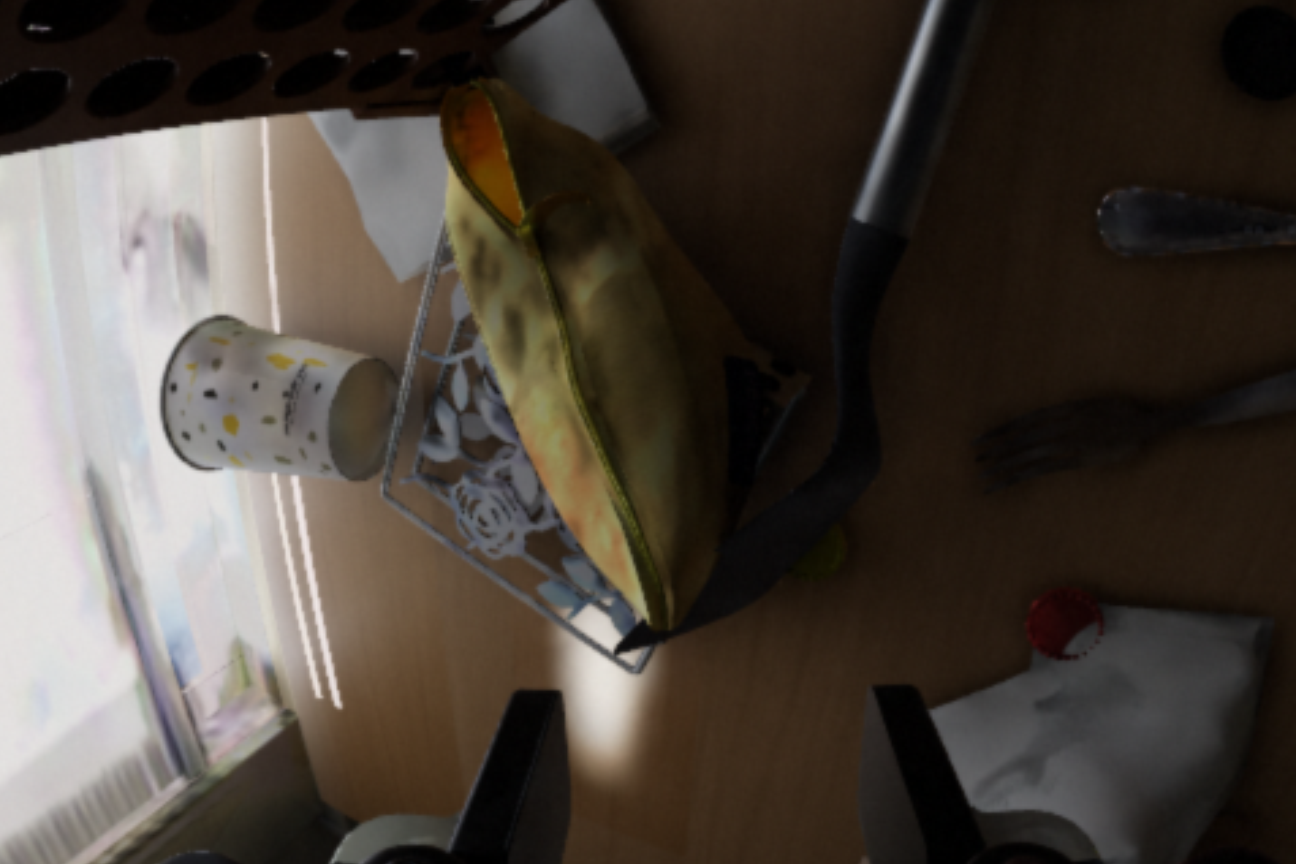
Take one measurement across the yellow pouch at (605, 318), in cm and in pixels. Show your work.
Real size ≈ 8.0 cm
Opposite edges: (494, 374), (697, 273)
Size in pixels = √((697 - 494)² + (374 - 273)²) = 227 px
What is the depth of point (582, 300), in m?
0.291
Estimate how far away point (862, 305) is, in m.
0.282
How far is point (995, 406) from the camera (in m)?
0.315
